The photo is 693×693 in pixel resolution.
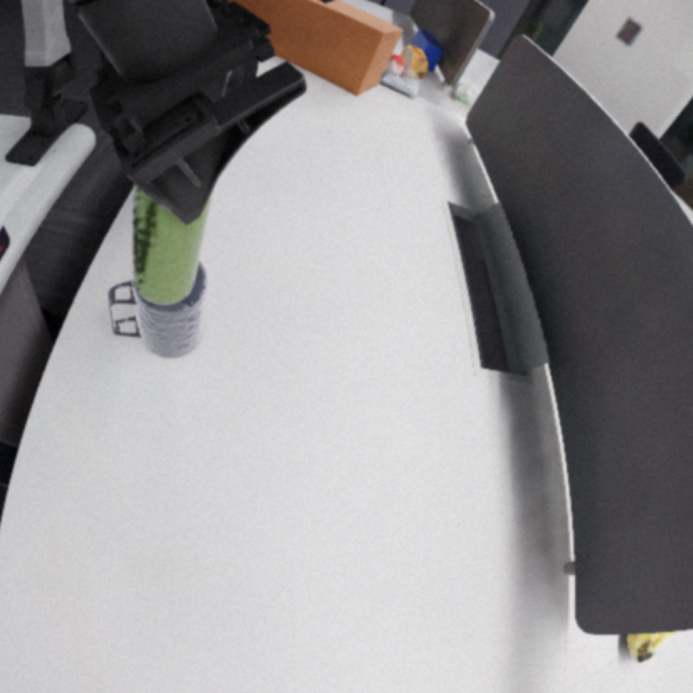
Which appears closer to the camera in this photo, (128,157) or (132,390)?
(128,157)

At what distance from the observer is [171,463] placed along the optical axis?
1.152ft

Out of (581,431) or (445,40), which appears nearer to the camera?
(581,431)

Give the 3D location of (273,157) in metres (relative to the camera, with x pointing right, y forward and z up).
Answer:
(-0.125, 0.609, 0.327)

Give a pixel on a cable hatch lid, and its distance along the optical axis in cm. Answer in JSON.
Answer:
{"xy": [513, 291], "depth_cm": 63.9}

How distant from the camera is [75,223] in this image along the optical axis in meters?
1.18

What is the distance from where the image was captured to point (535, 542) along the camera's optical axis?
0.46m

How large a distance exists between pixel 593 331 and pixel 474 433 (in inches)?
9.35

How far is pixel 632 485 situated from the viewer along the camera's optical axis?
39.1cm

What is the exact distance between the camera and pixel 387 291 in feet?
1.83

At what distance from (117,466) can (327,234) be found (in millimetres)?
427

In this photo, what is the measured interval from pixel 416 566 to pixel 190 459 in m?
0.27

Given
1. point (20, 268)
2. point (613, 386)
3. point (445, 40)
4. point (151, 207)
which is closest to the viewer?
point (151, 207)

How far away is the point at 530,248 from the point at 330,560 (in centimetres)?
62.1

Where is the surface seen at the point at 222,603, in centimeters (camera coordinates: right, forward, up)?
(-11.1, 30.8, -25.3)

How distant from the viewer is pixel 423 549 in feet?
1.33

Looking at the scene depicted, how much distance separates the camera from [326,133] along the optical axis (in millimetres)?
702

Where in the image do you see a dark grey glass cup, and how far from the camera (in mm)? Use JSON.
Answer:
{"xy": [168, 326], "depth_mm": 339}

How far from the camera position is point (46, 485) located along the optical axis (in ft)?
0.94
